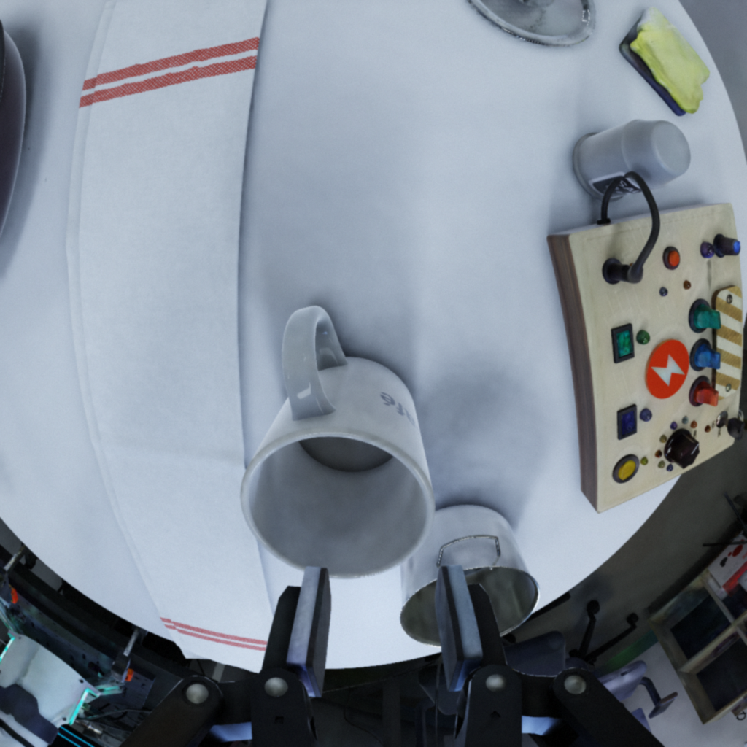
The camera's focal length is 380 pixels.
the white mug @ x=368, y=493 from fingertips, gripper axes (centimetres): 0.6 left, 3.9 down, 10.2 forward
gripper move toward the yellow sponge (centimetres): 20.5 right, 23.3 up, 11.4 forward
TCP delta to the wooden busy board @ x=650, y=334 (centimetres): 16.5 right, 6.1 up, 10.3 forward
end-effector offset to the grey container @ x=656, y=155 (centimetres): 12.7 right, 15.6 up, 6.3 forward
